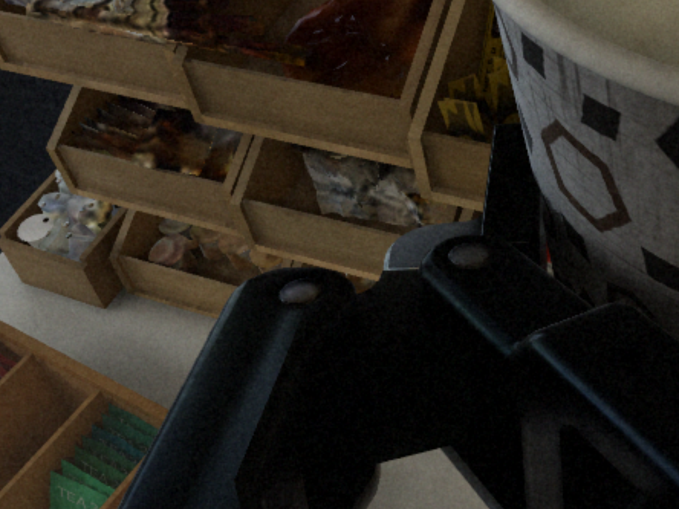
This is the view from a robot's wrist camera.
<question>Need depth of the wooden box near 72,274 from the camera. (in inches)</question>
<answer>37.2</answer>
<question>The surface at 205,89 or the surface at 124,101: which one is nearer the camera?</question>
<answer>surface at 205,89</answer>
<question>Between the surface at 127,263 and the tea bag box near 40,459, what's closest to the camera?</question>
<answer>tea bag box near 40,459</answer>
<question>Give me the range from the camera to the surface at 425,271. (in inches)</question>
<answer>4.7</answer>
